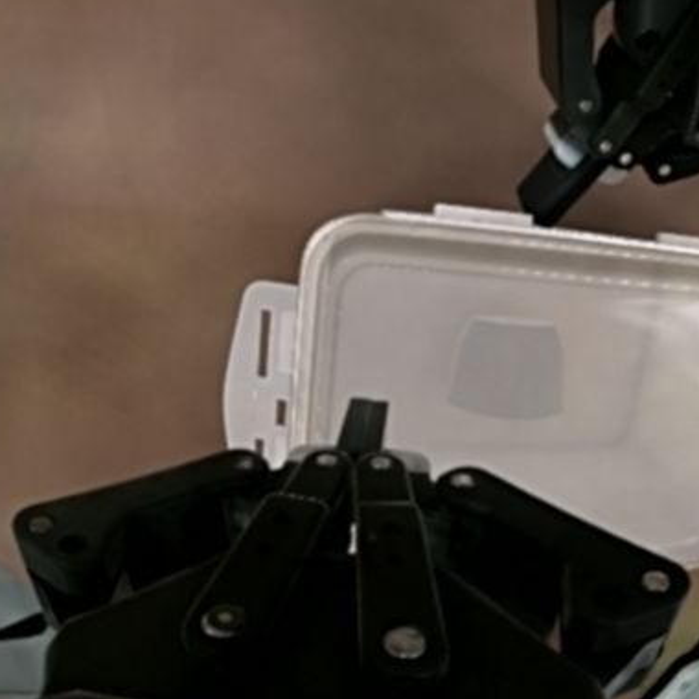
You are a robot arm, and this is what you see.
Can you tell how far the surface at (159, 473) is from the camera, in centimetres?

11.2 centimetres.

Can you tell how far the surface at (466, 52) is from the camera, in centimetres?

25.1 centimetres.

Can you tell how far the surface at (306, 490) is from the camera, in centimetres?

11.0 centimetres.

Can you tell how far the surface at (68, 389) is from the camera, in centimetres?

30.9 centimetres.

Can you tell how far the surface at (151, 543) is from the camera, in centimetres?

11.4 centimetres.

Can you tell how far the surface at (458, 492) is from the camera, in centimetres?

10.9 centimetres.

